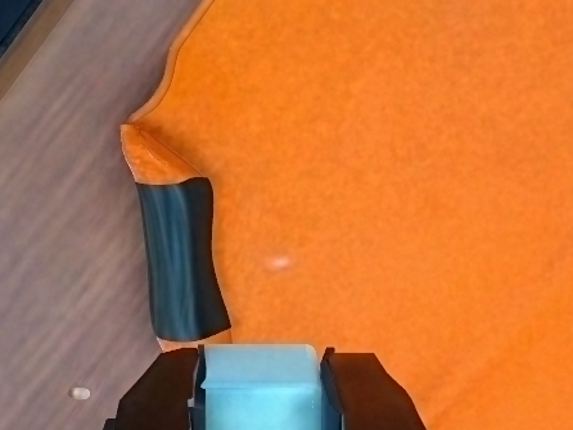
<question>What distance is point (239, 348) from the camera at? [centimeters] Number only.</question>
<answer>19.4</answer>
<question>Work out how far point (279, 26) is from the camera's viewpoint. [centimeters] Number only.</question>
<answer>25.3</answer>
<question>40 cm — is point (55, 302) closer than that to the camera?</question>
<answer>yes</answer>
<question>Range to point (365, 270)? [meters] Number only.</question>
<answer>0.273</answer>
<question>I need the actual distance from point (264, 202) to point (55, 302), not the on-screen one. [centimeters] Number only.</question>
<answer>7.2</answer>
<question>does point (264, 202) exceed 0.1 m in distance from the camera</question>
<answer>yes</answer>
